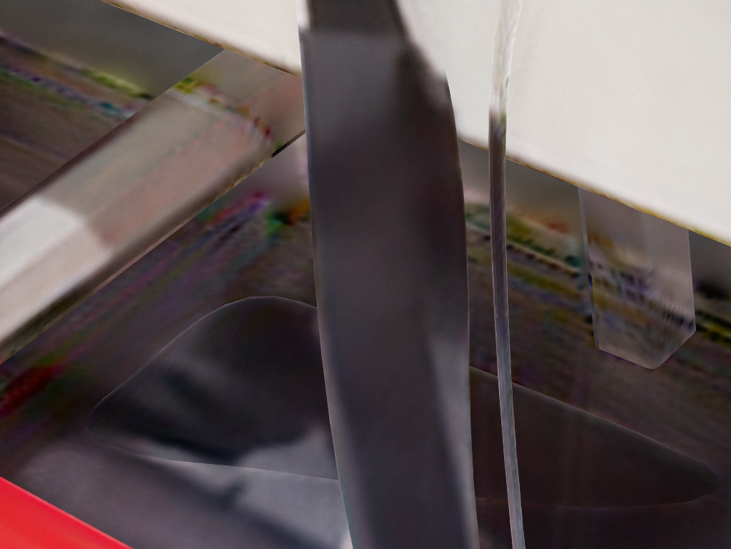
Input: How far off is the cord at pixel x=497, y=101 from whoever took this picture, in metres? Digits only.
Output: 0.623
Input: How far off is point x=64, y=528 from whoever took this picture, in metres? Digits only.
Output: 0.898
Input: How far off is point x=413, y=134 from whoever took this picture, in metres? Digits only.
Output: 0.682
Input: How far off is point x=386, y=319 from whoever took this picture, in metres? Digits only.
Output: 0.724
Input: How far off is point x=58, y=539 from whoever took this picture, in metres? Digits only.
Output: 0.894
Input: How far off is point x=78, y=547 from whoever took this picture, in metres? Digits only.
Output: 0.890
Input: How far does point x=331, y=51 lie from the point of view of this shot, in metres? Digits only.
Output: 0.680
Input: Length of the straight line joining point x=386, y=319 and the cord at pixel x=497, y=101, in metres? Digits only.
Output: 0.117
